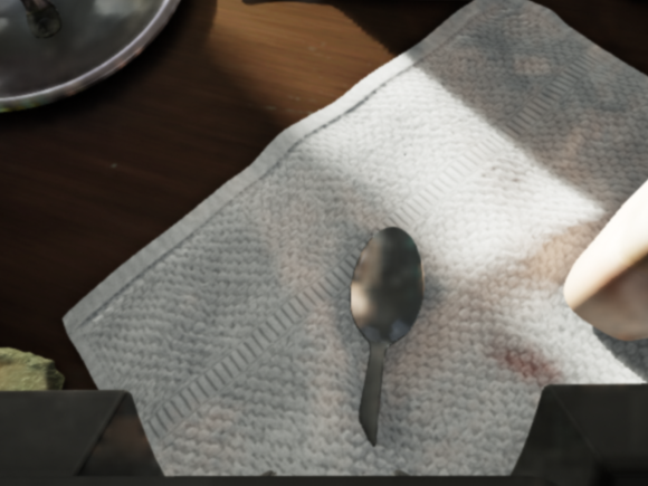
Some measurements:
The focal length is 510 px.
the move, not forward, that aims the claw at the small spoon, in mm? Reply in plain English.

Roughly 27 millimeters to the right and 17 millimeters up.

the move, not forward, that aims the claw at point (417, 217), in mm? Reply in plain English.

Roughly 39 millimeters to the right and 41 millimeters up.

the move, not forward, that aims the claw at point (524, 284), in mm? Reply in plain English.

Roughly 81 millimeters to the right and 22 millimeters up.

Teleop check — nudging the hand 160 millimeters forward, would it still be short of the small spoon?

no

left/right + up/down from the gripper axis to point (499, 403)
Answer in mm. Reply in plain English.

To center point (499, 403) on the tool axis, the gripper moves 65 millimeters to the right and 11 millimeters down.

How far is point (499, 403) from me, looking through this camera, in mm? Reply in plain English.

Point (499, 403) sits about 195 millimeters away.

